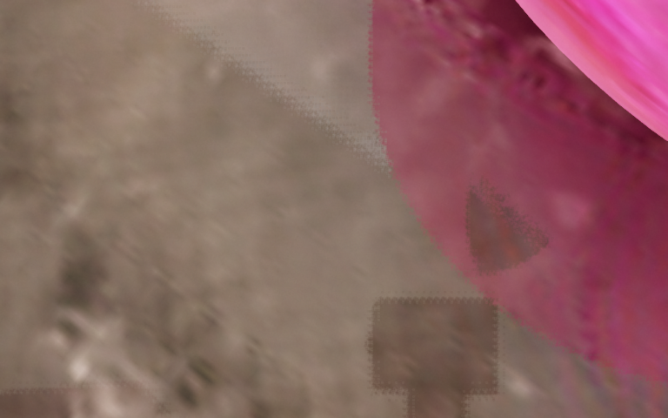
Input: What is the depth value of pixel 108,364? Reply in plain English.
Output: 126 millimeters or so.
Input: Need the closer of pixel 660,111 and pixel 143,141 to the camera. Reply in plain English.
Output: Pretty sure it's pixel 660,111.
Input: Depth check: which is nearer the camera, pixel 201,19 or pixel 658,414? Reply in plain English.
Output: The closer one is pixel 658,414.
